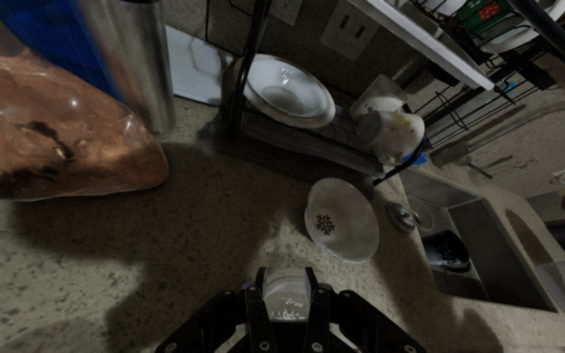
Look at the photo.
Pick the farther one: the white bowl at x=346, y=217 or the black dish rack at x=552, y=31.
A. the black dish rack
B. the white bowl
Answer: B
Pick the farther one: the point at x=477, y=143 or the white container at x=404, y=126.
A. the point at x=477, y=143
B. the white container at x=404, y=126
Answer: A
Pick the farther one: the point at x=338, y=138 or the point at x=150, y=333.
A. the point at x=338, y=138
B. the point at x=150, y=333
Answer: A
